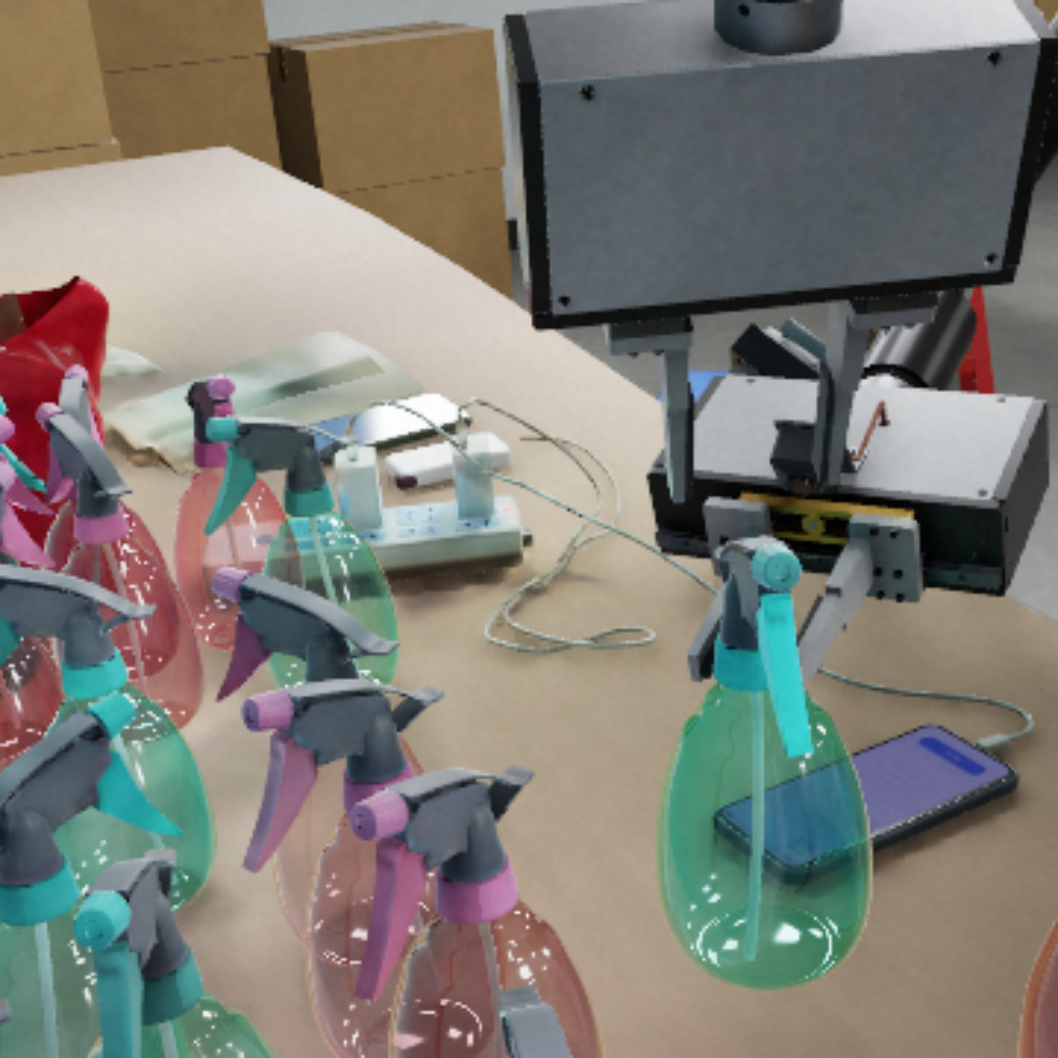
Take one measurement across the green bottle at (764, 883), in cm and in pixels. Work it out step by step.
Real size ≈ 11.9 cm
Endpoints: (764, 691), (764, 990)
Apparent size = 990 - 691 = 299 px
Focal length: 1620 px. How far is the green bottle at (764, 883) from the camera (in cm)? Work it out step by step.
Distance = focal length · real size / apparent size = 1620 · 11.9 / 299 = 64.5 cm
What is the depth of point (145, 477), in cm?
141.1
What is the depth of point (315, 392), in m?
1.55
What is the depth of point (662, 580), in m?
1.18
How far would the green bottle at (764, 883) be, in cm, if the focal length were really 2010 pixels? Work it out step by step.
Distance = focal length · real size / apparent size = 2010 · 11.9 / 299 = 80.0 cm
